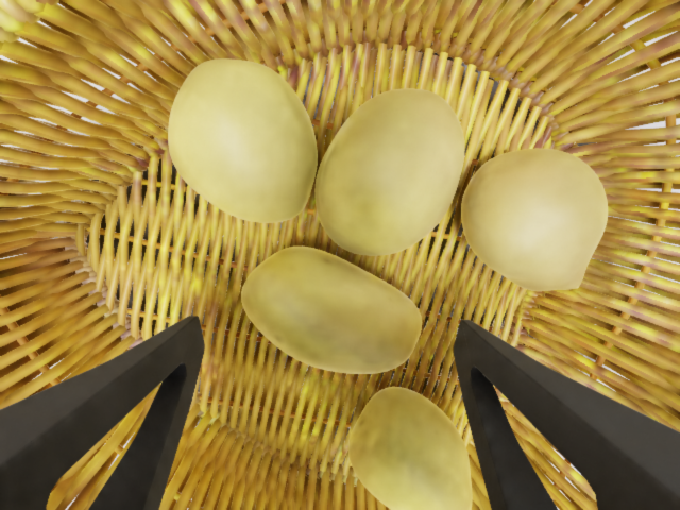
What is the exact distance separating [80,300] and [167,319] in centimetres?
3.5

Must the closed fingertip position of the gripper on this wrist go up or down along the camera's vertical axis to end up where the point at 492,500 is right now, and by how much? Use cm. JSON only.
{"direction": "down", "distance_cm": 3.9}

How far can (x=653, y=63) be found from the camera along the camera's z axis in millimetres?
107

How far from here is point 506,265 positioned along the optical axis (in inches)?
4.80

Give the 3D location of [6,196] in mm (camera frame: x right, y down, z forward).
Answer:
(-104, -18, 112)

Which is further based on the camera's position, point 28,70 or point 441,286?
point 441,286

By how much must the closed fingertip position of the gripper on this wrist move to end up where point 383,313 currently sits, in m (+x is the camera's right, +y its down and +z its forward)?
(0.018, -0.005, 0.007)

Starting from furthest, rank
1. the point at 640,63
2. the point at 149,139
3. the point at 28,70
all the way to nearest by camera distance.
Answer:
the point at 149,139 → the point at 640,63 → the point at 28,70

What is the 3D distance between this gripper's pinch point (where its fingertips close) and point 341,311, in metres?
0.008

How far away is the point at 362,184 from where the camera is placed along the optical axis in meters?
0.11

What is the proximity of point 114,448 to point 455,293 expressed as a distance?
15.2 centimetres

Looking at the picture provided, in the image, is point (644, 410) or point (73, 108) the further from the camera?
point (644, 410)

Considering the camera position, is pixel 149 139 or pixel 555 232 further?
pixel 149 139

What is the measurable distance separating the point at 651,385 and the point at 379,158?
0.392 ft

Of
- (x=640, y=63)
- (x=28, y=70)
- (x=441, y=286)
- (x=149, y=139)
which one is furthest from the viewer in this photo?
(x=441, y=286)

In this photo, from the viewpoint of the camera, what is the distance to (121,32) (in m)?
0.09

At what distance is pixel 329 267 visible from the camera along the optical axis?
0.13 metres

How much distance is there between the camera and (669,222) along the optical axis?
0.12 metres

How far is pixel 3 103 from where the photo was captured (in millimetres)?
88

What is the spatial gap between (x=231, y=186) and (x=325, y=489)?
0.516 ft

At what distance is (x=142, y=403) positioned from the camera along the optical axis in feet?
0.51

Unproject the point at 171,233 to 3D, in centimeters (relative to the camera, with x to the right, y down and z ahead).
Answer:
(-7.3, -0.9, 15.5)

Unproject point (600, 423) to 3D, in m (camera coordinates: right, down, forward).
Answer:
(0.044, 0.029, 0.061)

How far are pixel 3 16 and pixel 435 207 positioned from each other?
11.0cm

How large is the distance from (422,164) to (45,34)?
0.10 m

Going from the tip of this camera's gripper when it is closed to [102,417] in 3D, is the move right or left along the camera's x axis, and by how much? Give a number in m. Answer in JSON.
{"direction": "left", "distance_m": 0.042}

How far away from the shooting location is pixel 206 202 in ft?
0.49
